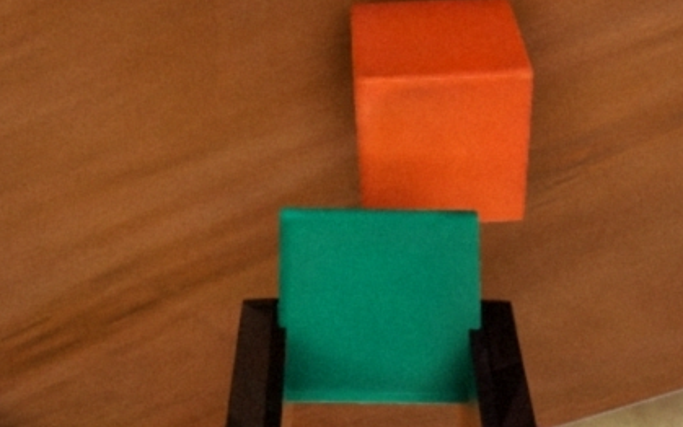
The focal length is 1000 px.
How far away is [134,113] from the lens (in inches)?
7.78

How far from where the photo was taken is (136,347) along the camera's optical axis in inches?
9.20

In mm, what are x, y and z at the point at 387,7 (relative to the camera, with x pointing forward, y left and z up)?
(181, -8, 37)

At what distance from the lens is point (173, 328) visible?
23.0 cm

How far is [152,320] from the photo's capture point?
229 mm

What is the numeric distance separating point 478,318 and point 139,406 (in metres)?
0.127

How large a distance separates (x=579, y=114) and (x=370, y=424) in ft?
0.319

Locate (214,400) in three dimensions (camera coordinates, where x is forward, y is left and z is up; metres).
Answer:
(0.244, 0.031, -0.046)

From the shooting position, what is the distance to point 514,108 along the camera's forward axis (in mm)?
162

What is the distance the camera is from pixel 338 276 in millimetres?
145

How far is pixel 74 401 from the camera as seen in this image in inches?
9.61

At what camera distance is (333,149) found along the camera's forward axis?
7.96 inches

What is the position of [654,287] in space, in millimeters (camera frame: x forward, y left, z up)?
(223, -70, -17)

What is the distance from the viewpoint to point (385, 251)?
0.478ft

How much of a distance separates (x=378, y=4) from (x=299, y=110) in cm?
2.8
